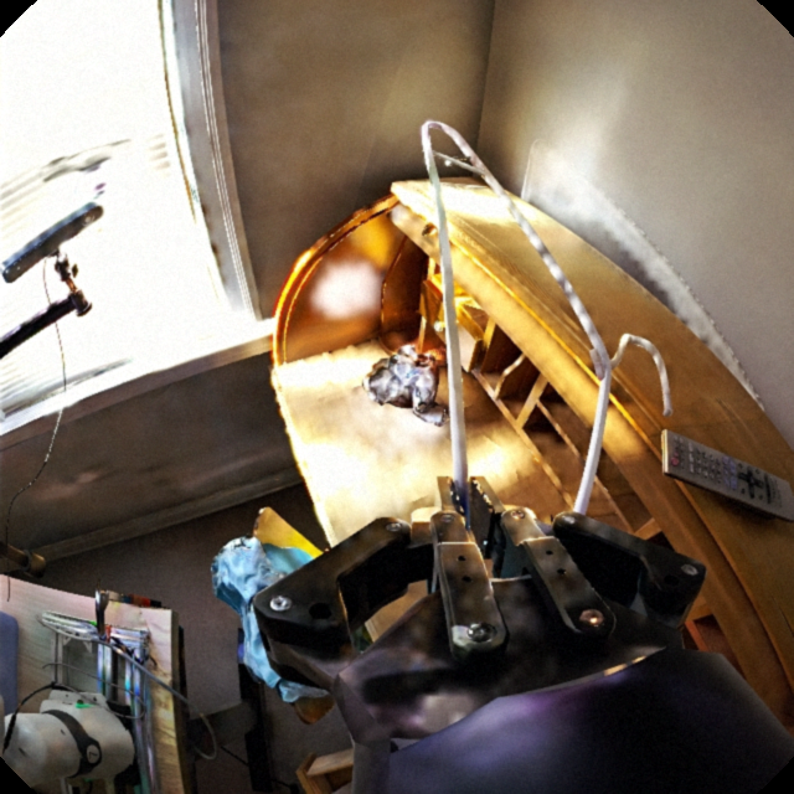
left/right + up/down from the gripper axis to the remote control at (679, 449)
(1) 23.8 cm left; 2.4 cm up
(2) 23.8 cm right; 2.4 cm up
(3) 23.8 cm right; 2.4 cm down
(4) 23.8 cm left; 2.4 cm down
(3) 23.8 cm right; 2.4 cm down
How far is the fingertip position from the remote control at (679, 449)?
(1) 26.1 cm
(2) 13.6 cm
(1) 26.1 cm
